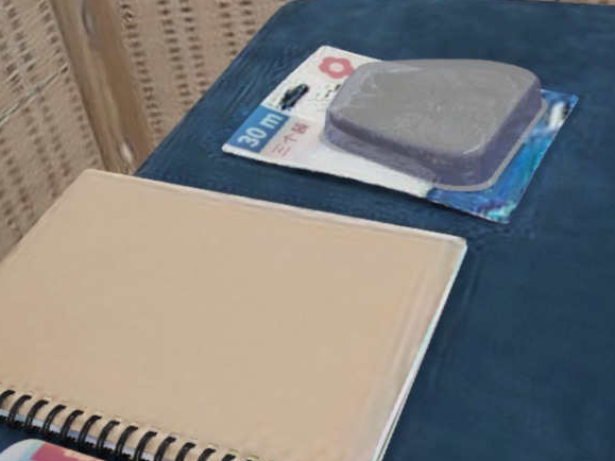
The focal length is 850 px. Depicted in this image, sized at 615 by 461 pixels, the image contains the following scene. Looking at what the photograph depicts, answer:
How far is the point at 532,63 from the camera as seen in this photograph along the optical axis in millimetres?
527

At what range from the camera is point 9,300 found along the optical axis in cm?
39.4

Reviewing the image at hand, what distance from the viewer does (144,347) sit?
361 millimetres

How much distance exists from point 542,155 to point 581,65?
104 mm

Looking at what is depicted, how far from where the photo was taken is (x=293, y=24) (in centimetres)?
60.2

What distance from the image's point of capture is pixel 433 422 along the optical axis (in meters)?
0.327

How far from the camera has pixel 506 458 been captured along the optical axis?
0.311 m

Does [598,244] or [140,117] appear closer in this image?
[598,244]

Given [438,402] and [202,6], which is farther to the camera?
[202,6]

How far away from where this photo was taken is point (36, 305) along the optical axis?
389 mm

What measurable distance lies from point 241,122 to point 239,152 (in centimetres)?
3.6

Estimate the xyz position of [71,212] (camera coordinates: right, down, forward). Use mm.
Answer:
(-121, -9, 437)

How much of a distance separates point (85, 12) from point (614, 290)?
2.221ft

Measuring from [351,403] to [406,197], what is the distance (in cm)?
14.2

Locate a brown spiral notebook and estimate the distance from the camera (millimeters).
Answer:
[153,292], 386 millimeters

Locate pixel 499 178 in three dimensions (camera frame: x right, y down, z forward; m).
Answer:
(0.100, -0.027, 0.438)

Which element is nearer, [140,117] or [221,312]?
[221,312]

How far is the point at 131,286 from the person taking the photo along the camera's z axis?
0.391 m
